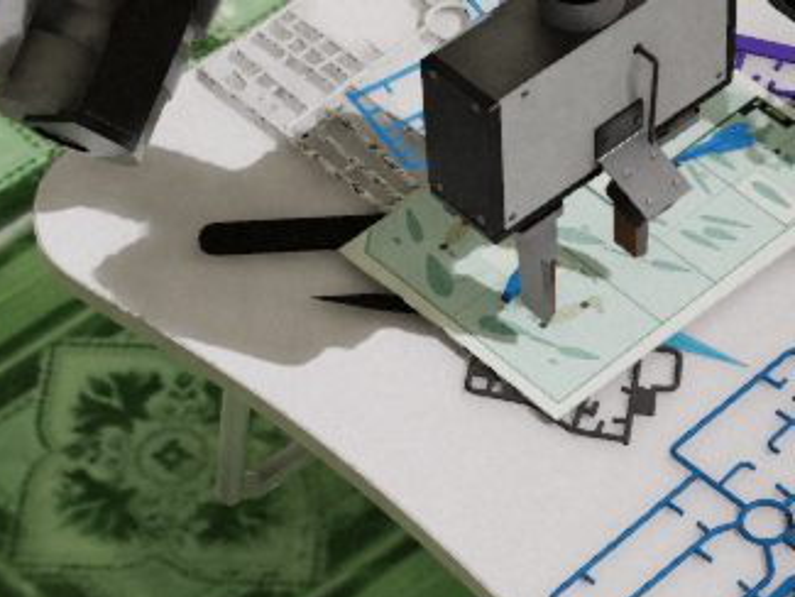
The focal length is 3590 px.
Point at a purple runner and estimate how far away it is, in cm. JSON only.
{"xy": [766, 52], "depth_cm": 175.5}
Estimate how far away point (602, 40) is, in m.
1.495
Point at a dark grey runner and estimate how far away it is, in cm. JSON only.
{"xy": [642, 395], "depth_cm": 162.7}
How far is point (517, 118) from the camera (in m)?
1.487
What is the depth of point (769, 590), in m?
1.556
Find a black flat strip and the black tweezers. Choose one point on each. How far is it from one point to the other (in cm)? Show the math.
Black flat strip: at (214, 236), depth ≈ 171.5 cm
Black tweezers: at (365, 299), depth ≈ 168.0 cm
Difference in the image plane ≈ 7.7 cm
Depth difference = 171.5 - 168.0 = 3.5 cm
Total distance = √(difference in the image plane² + depth difference²) = √(7.7² + 3.5²) = 8.5 cm
